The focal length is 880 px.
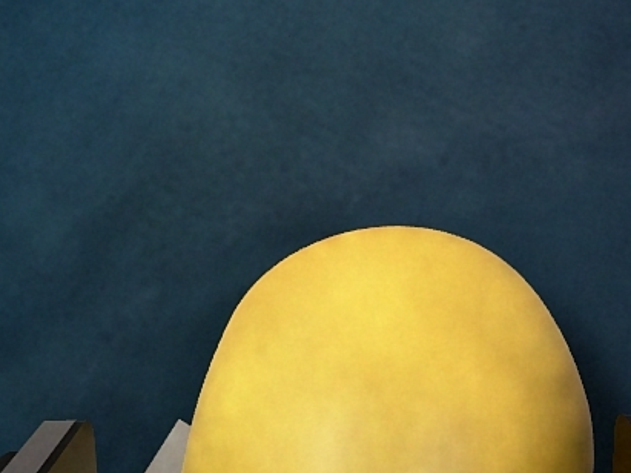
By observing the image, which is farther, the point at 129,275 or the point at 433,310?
the point at 129,275

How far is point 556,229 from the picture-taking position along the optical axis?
208 mm

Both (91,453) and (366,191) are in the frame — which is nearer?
(91,453)

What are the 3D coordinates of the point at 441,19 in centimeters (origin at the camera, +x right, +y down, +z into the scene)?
(3.2, -5.5, 22.3)

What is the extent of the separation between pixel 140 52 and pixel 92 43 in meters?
0.013

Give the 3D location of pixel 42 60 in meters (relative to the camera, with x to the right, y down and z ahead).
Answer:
(-0.070, -0.045, 0.225)

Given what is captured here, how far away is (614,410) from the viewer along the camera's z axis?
19.6 centimetres

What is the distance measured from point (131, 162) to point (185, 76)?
0.026 m

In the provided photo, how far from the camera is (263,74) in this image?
221 millimetres

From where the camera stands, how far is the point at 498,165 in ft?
0.697

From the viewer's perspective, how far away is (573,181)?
21.1 centimetres

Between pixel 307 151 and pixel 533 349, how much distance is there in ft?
0.303

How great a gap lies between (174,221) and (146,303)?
2.1cm

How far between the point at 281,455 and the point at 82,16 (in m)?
0.144

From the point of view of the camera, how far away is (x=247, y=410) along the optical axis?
0.443ft

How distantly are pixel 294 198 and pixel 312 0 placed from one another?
0.053 metres

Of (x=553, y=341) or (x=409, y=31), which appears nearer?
(x=553, y=341)

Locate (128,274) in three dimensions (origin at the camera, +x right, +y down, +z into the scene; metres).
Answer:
(-0.044, 0.009, 0.209)

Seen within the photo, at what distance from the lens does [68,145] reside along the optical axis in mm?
219

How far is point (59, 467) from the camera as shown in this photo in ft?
0.417

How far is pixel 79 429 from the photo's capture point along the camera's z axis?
13.7 cm
